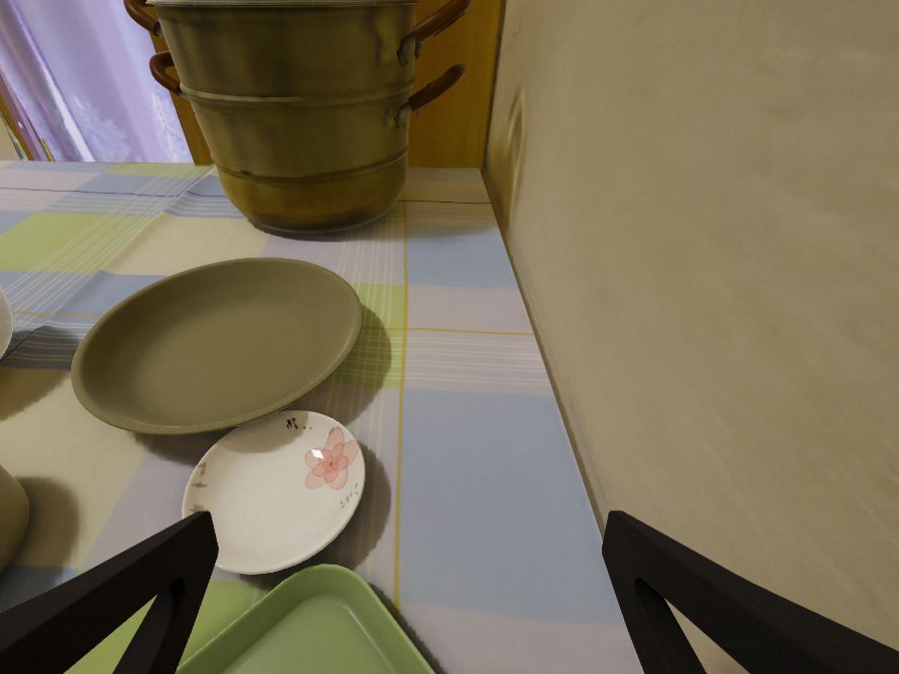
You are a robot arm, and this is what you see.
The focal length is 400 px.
Need depth of the large shallow dish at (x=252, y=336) from the camera. Use cm. Answer: About 35.5 cm.
Estimate the distance between the fingertips and the steamer pot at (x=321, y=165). Use cm. Answer: About 42.0 cm.
Figure out whether the steamer at (x=301, y=59) lies left or right of the hand. Answer: Left.
Tell me whether the steamer at (x=301, y=59) is above or below the gripper axis in the wrist view, and how far. Use cm. Answer: Up by 20.0 cm.
